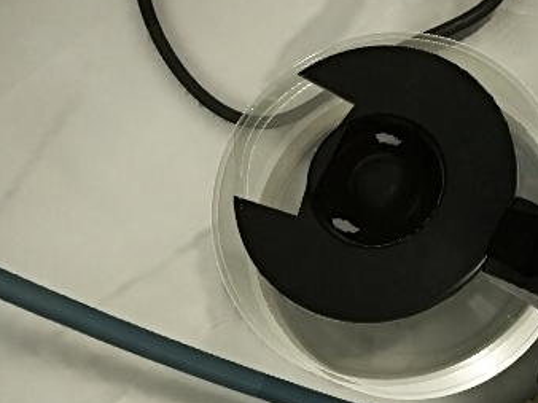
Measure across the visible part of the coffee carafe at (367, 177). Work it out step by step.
Actual span ≈ 12.7 cm
Edges: (285, 70), (509, 364)
Span in pixels = √((509 − 285)² + (364 − 70)²) = 370 px
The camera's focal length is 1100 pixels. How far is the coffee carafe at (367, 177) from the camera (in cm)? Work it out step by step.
Distance from the camera = focal length × actual span / span in pixels = 1100 × 12.7 / 370 = 37.8 cm
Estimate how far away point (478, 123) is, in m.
0.350
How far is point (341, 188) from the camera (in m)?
0.360
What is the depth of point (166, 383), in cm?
44.4
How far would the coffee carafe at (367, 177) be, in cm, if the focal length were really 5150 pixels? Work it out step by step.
Distance from the camera = focal length × actual span / span in pixels = 5150 × 12.7 / 370 = 176.8 cm
